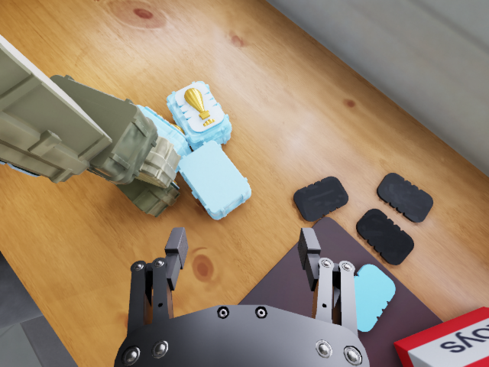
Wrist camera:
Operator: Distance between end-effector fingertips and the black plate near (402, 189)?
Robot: The black plate near (402, 189) is 328 millimeters away.
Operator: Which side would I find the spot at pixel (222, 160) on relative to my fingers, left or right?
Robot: Confirmed: left.
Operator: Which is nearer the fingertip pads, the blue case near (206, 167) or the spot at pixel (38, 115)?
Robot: the spot at pixel (38, 115)
